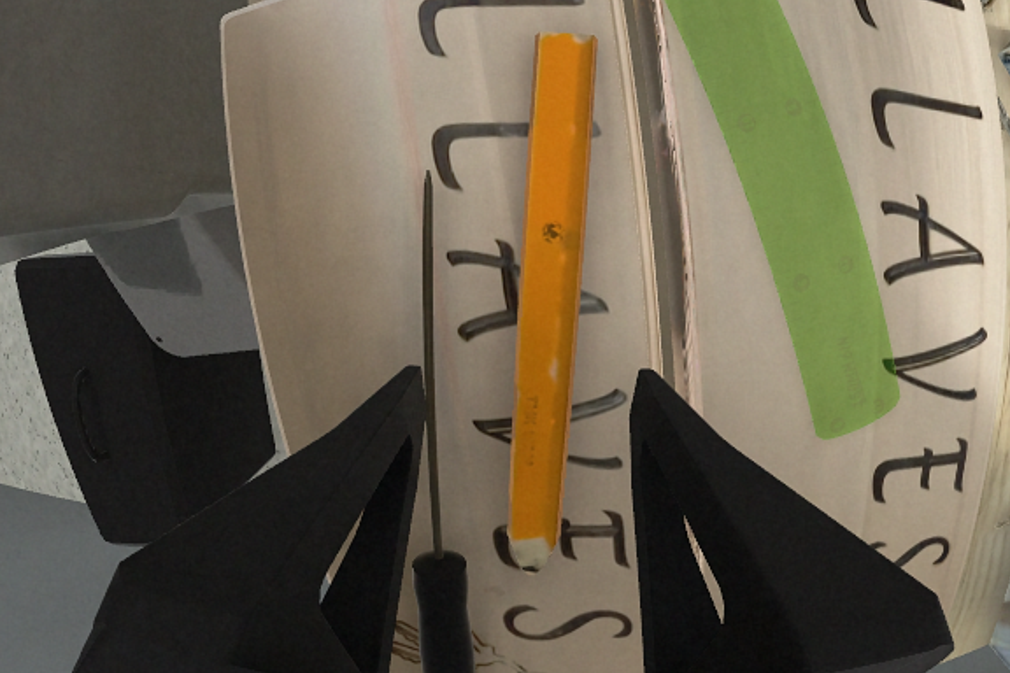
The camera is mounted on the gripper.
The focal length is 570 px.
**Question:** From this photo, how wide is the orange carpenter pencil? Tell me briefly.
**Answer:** 16 millimeters

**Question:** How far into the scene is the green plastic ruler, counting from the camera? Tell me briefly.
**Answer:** Depth: 159 millimeters.

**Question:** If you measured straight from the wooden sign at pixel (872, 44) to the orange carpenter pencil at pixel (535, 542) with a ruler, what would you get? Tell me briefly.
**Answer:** Around 190 millimeters, point to point.

